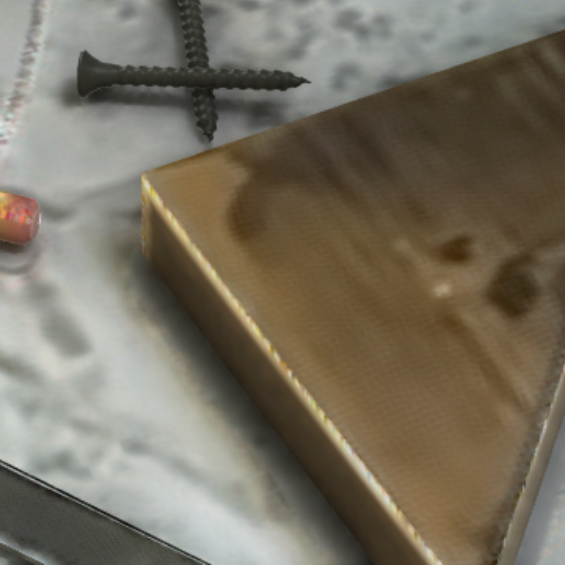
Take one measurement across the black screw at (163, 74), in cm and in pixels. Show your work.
Physical size ≈ 3.5 cm
Edges: (77, 74), (293, 74)
Apparent size = 293 - 77 = 216 px
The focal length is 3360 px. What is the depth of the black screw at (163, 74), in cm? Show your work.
Distance from the camera = focal length × physical size / apparent size = 3360 × 3.5 / 216 = 54.4 cm
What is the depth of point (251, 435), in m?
0.50
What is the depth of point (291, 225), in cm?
50.6
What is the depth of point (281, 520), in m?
0.49
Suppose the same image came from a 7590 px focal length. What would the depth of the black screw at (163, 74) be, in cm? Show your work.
Distance from the camera = focal length × physical size / apparent size = 7590 × 3.5 / 216 = 123.0 cm
